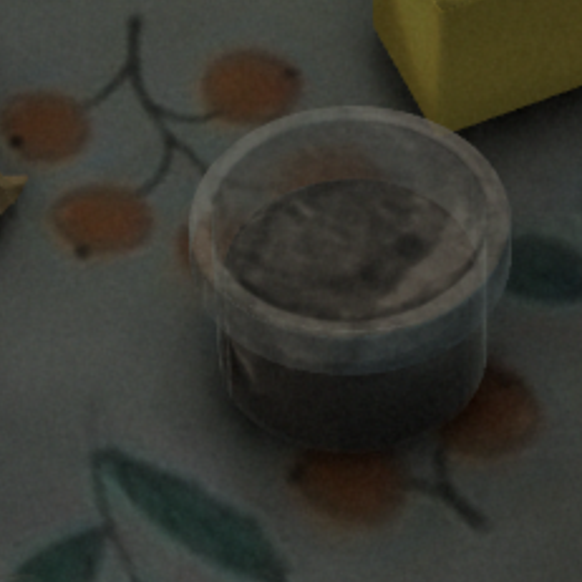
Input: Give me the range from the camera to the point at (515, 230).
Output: 90.1 centimetres
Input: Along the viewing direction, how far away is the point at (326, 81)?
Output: 92.9 centimetres
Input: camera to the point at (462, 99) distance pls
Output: 91.2 centimetres
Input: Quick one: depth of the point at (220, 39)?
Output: 93.9 centimetres
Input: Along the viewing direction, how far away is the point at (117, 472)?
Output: 86.3 centimetres
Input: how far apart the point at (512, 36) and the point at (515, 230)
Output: 3.8 centimetres
